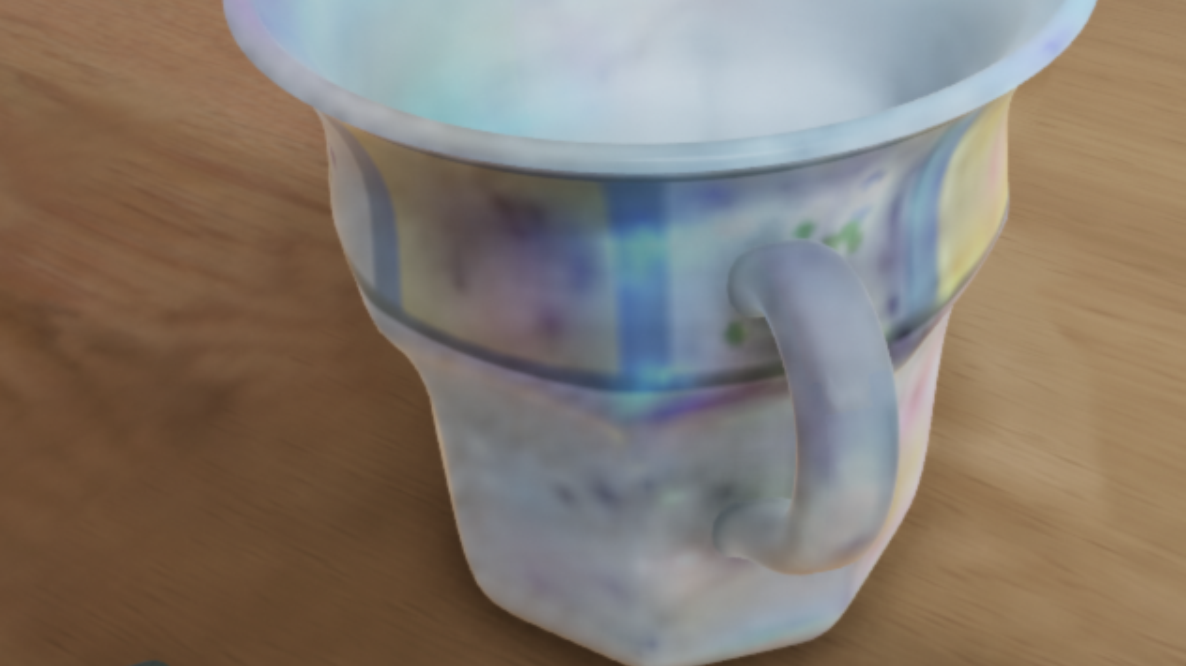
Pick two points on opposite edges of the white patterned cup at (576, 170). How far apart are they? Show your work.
Actual size ≈ 6.9 cm
Opposite edges: (238, 46), (951, 308)
Size in the image = √((951 − 238)² + (308 − 46)²) = 760 px
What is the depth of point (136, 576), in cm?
18.5
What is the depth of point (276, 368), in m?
0.216
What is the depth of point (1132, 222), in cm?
24.4
